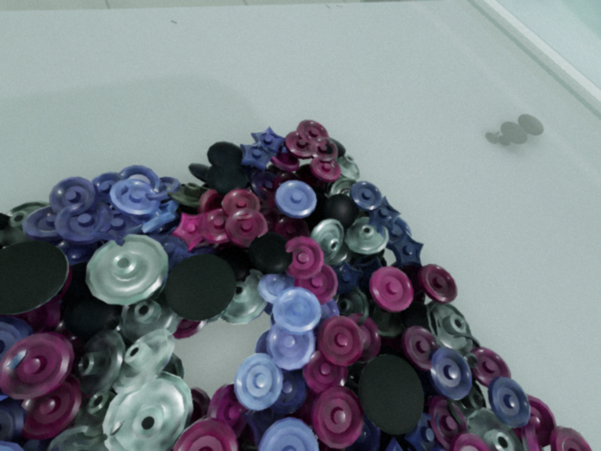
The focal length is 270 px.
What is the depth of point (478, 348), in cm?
8.5
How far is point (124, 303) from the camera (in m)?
0.07
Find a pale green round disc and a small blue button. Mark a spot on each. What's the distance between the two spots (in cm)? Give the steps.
Pale green round disc: pixel (117, 282), depth ≈ 6.8 cm
Small blue button: pixel (516, 409), depth ≈ 7.5 cm
Gap in the image plane ≈ 11.2 cm
Depth gap = 7.5 − 6.8 = 0.7 cm
Distance = √(gap in the image plane² + depth gap²) = √(11.2² + 0.7²) = 11.2 cm
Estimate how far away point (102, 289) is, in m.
0.07
